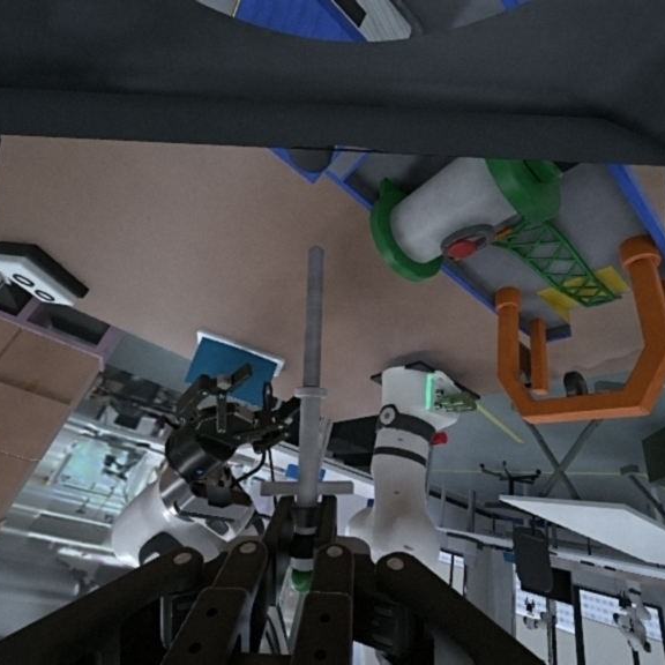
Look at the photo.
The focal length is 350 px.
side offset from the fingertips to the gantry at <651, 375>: right by 17.0 centimetres
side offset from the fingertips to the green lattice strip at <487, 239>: right by 8.7 centimetres
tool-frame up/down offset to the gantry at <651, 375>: up by 6.0 centimetres
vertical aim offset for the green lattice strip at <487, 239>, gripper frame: up by 12.9 centimetres
